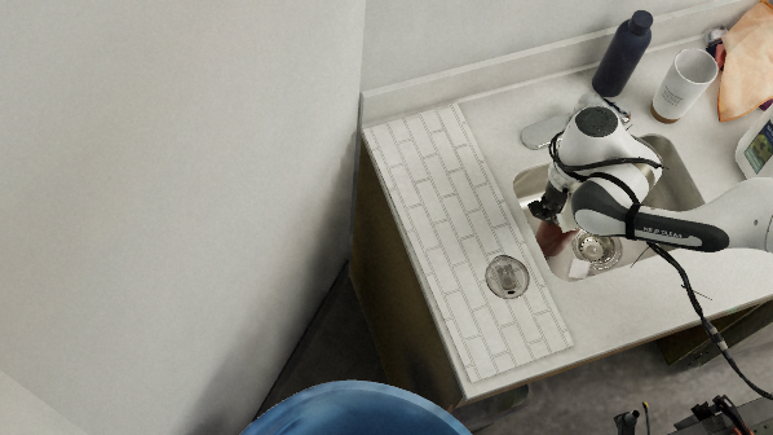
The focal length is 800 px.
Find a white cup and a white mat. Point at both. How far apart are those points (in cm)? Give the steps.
White cup: pixel (694, 78), depth ≈ 169.4 cm
White mat: pixel (441, 143), depth ≈ 168.8 cm
Offset in the image plane ≈ 55.4 cm
Depth offset = 169.4 − 168.8 = 0.6 cm
Total distance = √(offset in the image plane² + depth offset²) = √(55.4² + 0.6²) = 55.4 cm
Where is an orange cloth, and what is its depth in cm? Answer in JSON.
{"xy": [747, 65], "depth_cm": 175.0}
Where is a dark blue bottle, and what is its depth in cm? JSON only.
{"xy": [606, 74], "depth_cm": 170.8}
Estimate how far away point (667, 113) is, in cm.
171.5
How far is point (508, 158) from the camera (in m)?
1.693
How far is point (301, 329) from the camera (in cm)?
222.5
